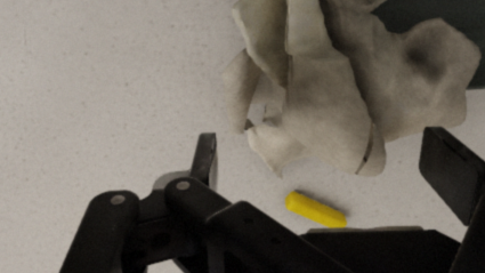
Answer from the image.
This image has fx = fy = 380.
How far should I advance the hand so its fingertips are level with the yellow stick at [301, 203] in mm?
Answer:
roughly 85 mm
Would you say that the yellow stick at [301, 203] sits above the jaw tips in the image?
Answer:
no
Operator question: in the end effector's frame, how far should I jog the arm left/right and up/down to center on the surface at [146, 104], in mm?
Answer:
95 mm left; 16 mm down
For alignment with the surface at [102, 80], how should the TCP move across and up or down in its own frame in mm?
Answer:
121 mm left; 2 mm up
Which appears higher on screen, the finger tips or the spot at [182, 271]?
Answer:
the finger tips
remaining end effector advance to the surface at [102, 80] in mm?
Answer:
roughly 77 mm
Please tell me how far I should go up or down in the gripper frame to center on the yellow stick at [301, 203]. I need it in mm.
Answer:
97 mm down
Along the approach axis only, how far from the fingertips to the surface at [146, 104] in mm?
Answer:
roughly 81 mm
